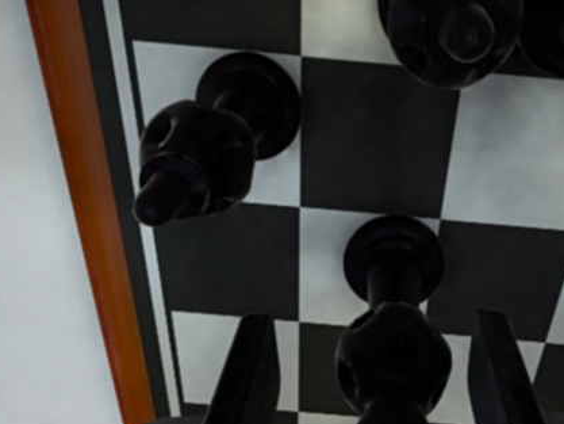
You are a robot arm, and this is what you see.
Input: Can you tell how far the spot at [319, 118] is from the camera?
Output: Approx. 142 mm
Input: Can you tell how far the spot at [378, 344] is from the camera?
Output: Approx. 102 mm
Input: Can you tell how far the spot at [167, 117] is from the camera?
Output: Approx. 101 mm
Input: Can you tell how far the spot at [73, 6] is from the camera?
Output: Approx. 143 mm
